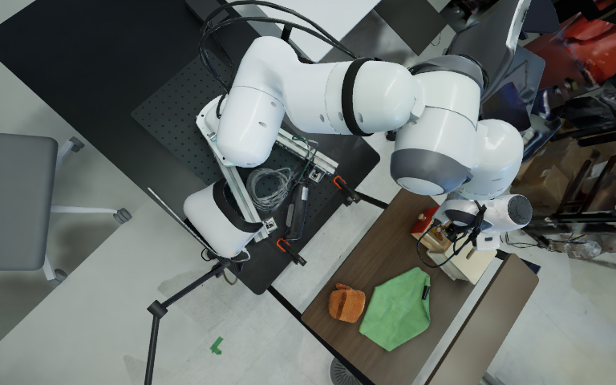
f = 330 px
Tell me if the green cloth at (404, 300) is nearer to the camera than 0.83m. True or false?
False
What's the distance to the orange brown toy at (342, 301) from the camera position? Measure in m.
1.06m
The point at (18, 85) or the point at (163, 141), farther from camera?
The point at (18, 85)
